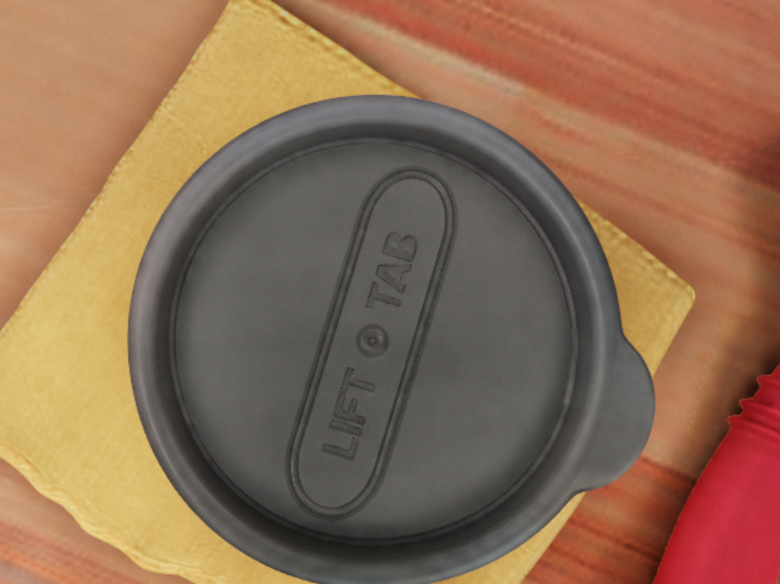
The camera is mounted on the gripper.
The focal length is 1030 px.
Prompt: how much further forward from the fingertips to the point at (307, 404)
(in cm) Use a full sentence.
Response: Depth-wise, along the approach, the point at (307, 404) lies in front of the fingers by 3.7 centimeters.

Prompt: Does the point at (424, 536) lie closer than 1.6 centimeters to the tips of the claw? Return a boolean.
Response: False

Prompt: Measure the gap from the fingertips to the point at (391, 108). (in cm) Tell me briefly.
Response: The point at (391, 108) sits 6.1 centimeters from the gripper's fingertips.

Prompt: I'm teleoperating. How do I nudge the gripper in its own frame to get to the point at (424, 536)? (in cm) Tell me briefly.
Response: Move 0.6 centimeters right, 1.7 centimeters down and 3.1 centimeters forward.

